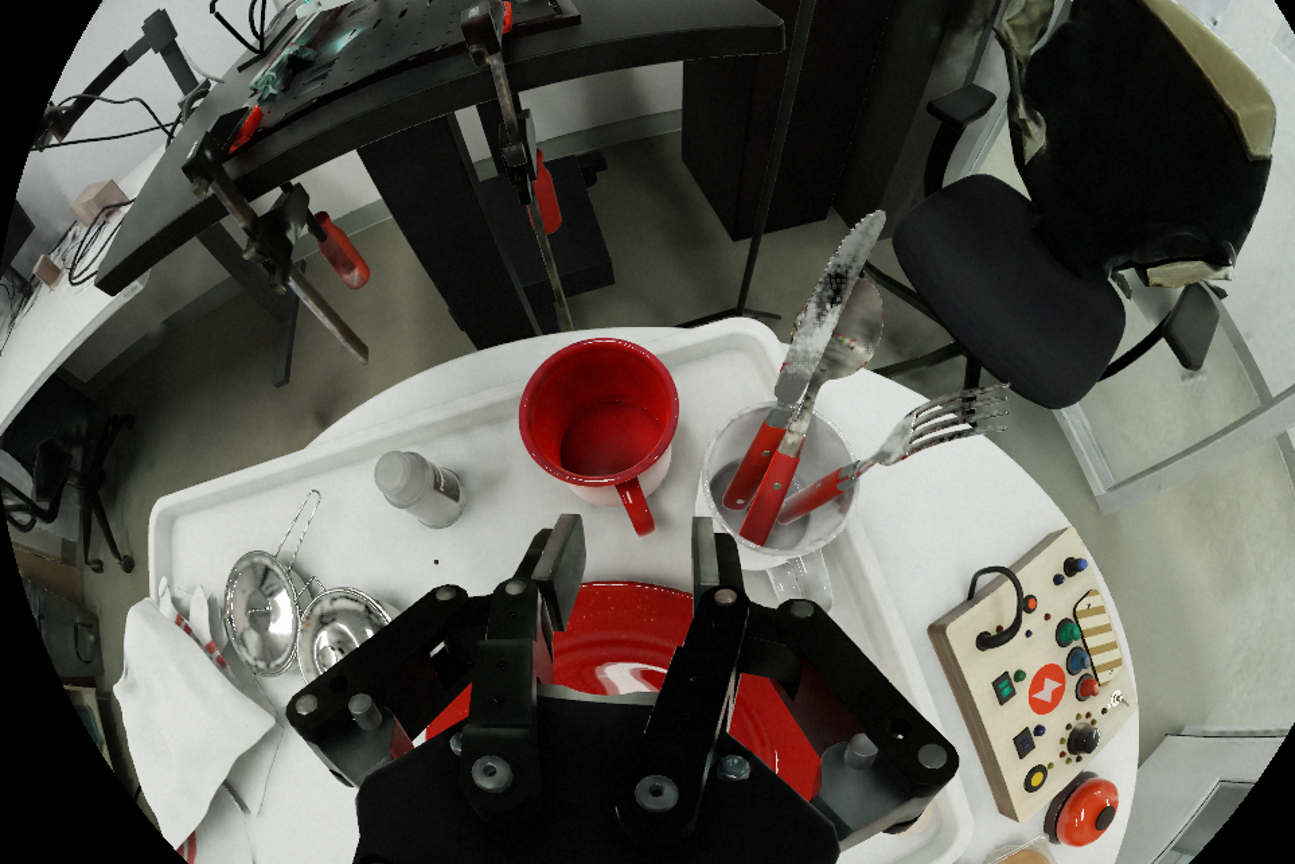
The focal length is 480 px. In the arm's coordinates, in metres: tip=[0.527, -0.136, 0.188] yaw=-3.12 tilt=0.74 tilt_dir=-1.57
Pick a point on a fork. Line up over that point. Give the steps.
Fork: at (898, 438)
Going straight down, the gripper lands at: (656, 569)
Error right in the picture ≈ 0.105 m
Error up in the picture ≈ 0.040 m
Picture right, in the arm's axes = (cos(yaw), sin(yaw)) = (cos(-3.12), sin(-3.12)) = (-1.000, -0.022)
Picture up, in the arm's axes = (-sin(yaw), cos(yaw)) = (0.022, -1.000)
Move = error right × picture right + error up × picture up = 0.105 × (-1.000, -0.022) + 0.040 × (0.022, -1.000) = (-0.104, -0.042) m
Target = tip + move = (0.527, -0.136) + (-0.104, -0.042) = (0.423, -0.178) m
Distance to move = √((-0.104)² + (-0.042)²) = 0.112 m
Lined up to begin with (within 0.02 m)? 0.112 ≥ 0.02, so no
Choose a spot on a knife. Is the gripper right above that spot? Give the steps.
Knife: at (814, 342)
Going straight down, the gripper lands at: (656, 569)
Error right in the picture ≈ 0.075 m
Error up in the picture ≈ 0.088 m
Picture right, in the arm's axes = (cos(yaw), sin(yaw)) = (cos(-3.12), sin(-3.12)) = (-1.000, -0.022)
Picture up, in the arm's axes = (-sin(yaw), cos(yaw)) = (0.022, -1.000)
Move = error right × picture right + error up × picture up = 0.075 × (-1.000, -0.022) + 0.088 × (0.022, -1.000) = (-0.073, -0.090) m
Target = tip + move = (0.527, -0.136) + (-0.073, -0.090) = (0.454, -0.226) m
Distance to move = √((-0.073)² + (-0.090)²) = 0.116 m
Lined up (within 0.02 m)? 0.116 ≥ 0.02, so no
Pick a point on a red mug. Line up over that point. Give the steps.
Red mug: at (617, 451)
Going straight down, the gripper lands at: (656, 569)
Error right in the picture ≈ -0.028 m
Error up in the picture ≈ 0.082 m
Picture right, in the arm's axes = (cos(yaw), sin(yaw)) = (cos(-3.12), sin(-3.12)) = (-1.000, -0.022)
Picture up, in the arm's axes = (-sin(yaw), cos(yaw)) = (0.022, -1.000)
Move = error right × picture right + error up × picture up = -0.028 × (-1.000, -0.022) + 0.082 × (0.022, -1.000) = (0.030, -0.081) m
Target = tip + move = (0.527, -0.136) + (0.030, -0.081) = (0.557, -0.217) m
Distance to move = √(0.030² + (-0.081)²) = 0.086 m
Lined up to begin with (within 0.02 m)? 0.086 ≥ 0.02, so no
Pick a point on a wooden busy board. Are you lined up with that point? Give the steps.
Wooden busy board: at (1034, 722)
Going straight down, the gripper lands at: (656, 569)
Error right in the picture ≈ 0.269 m
Error up in the picture ≈ -0.143 m
Picture right, in the arm's axes = (cos(yaw), sin(yaw)) = (cos(-3.12), sin(-3.12)) = (-1.000, -0.022)
Picture up, in the arm's axes = (-sin(yaw), cos(yaw)) = (0.022, -1.000)
Move = error right × picture right + error up × picture up = 0.269 × (-1.000, -0.022) + (-0.143) × (0.022, -1.000) = (-0.272, 0.137) m
Target = tip + move = (0.527, -0.136) + (-0.272, 0.137) = (0.255, 0.001) m
Distance to move = √((-0.272)² + 0.137²) = 0.305 m
Lined up (within 0.02 m)? 0.305 ≥ 0.02, so no
